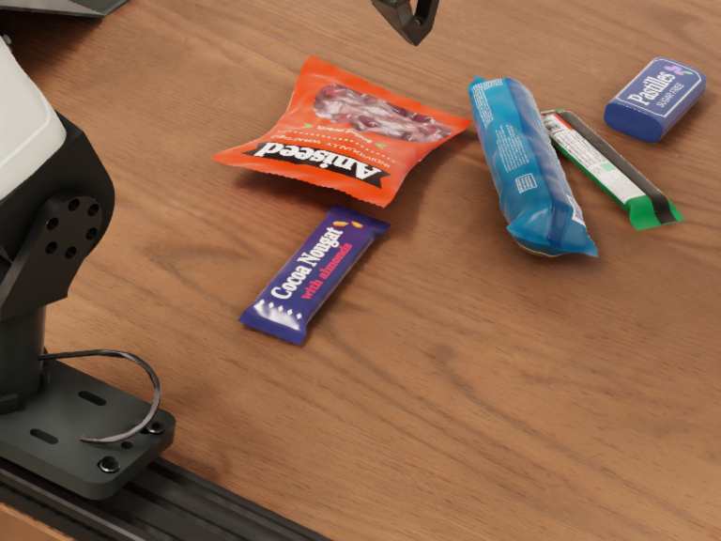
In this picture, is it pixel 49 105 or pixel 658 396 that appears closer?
pixel 49 105

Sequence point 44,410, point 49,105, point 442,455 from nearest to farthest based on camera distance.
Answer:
1. point 49,105
2. point 44,410
3. point 442,455

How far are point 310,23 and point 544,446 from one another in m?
0.454

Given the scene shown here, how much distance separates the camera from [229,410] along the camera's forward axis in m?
1.290

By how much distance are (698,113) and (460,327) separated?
0.322m

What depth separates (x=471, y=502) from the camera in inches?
49.40

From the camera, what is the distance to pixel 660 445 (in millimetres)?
1316

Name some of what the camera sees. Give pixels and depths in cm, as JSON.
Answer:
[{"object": "red candy bag", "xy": [322, 142], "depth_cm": 146.8}, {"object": "small blue candy pack", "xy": [658, 107], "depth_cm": 157.5}, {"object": "blue cookie pack", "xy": [526, 138], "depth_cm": 148.9}]

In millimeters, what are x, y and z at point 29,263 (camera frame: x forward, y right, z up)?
(1137, -155, 3)

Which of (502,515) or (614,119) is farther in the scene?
(614,119)

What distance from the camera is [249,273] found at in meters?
1.397

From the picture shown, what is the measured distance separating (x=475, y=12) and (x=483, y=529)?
551mm

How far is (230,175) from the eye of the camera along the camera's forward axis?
4.854 feet

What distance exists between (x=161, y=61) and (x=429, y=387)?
36.1cm

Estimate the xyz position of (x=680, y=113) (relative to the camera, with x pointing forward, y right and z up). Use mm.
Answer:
(1591, 210, 103)

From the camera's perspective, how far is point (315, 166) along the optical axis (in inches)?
57.01

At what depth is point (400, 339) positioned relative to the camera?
1.364 meters

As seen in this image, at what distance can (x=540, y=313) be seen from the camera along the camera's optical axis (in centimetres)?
140.3
